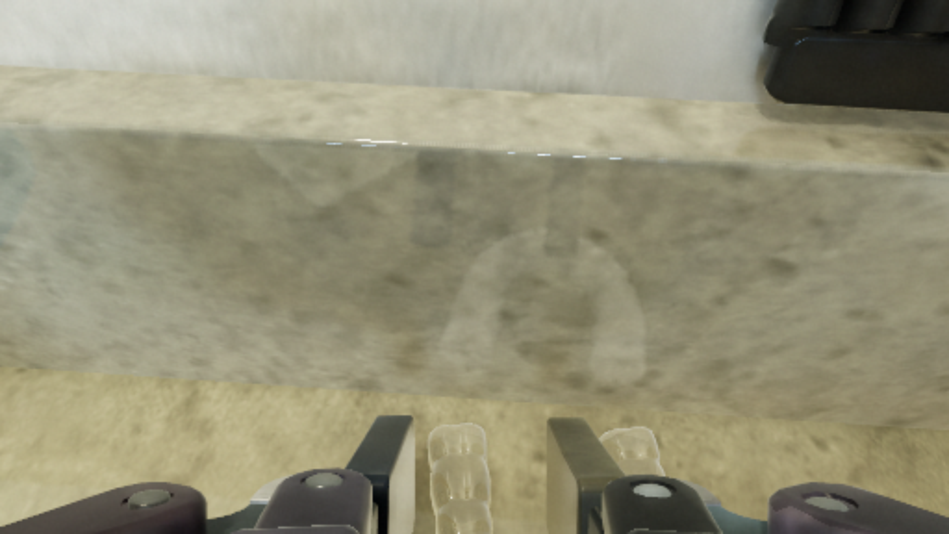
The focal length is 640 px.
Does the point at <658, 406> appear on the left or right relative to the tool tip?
Right.
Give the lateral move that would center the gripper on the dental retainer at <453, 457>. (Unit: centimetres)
0.6cm to the left.
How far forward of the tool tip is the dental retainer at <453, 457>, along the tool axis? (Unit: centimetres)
1.8cm.
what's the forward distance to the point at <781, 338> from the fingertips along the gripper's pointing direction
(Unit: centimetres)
1.2cm.
